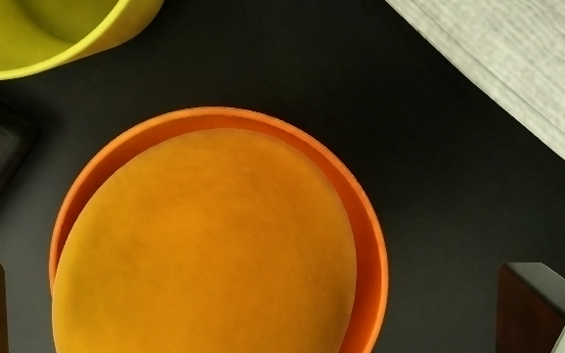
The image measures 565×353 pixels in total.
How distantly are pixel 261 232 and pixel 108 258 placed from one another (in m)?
0.028

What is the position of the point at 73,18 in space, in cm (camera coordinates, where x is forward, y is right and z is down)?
(22.7, -6.9, -5.3)

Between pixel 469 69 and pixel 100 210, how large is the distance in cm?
13.8

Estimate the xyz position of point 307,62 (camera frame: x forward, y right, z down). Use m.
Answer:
(0.230, 0.008, -0.039)

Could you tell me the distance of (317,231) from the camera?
0.439ft

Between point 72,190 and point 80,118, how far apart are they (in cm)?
8.8

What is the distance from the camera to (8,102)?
0.768 ft

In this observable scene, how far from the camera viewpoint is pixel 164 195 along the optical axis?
0.416 ft

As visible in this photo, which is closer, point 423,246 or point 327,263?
point 327,263

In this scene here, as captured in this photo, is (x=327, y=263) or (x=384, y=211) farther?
(x=384, y=211)

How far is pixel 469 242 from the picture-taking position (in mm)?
238

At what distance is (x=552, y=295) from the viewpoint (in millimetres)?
89

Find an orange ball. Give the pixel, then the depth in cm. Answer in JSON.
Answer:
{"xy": [170, 251], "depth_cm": 12.0}

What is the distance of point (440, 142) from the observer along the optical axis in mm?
234

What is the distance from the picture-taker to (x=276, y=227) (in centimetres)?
12.7

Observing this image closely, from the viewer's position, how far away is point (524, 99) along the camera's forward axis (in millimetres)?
221

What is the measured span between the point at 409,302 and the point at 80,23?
148mm

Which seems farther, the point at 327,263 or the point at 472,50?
the point at 472,50
